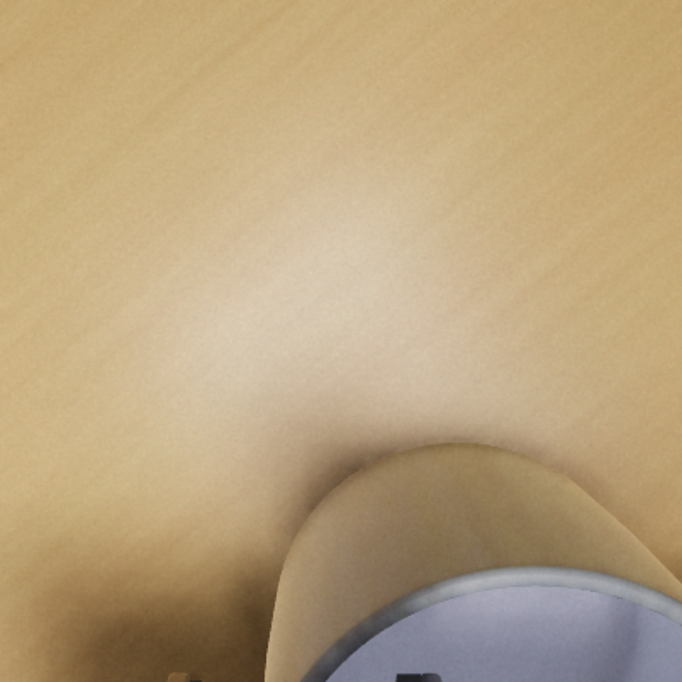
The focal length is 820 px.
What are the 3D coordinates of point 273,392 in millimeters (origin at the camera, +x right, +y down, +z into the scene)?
(-17, 13, 202)

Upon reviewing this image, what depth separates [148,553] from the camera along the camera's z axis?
0.664 feet

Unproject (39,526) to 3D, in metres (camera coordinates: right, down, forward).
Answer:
(-0.077, 0.048, 0.203)

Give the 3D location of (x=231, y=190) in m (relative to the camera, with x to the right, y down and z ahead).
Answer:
(-0.026, -0.035, 0.202)

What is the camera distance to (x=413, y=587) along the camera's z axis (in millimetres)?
110

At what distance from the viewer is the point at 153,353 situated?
20.2cm

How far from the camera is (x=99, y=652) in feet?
0.664

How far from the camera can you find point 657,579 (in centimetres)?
11.6

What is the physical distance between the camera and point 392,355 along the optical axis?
201 mm

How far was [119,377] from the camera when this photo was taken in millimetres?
202

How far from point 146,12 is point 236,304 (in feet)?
0.230

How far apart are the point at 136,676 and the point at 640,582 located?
143 millimetres

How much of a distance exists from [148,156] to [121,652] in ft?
0.409

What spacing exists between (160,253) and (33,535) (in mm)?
79

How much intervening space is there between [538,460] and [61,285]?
124 mm

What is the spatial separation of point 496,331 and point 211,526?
0.280 ft

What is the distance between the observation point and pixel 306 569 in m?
0.155

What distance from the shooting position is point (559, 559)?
0.367ft
